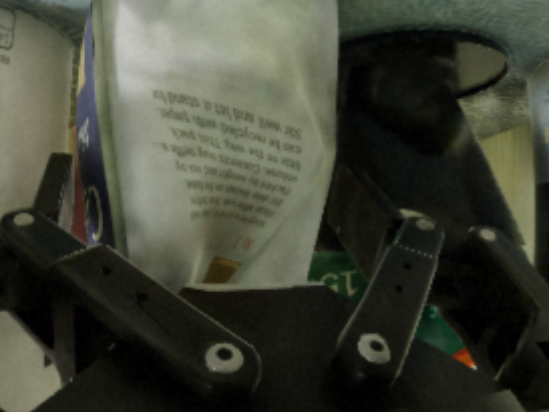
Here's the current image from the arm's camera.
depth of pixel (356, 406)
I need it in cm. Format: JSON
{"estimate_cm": 7.8}

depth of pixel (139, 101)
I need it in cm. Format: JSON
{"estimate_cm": 11.8}

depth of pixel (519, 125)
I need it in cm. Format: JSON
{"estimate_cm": 38.4}

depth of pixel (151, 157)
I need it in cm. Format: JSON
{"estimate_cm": 11.8}

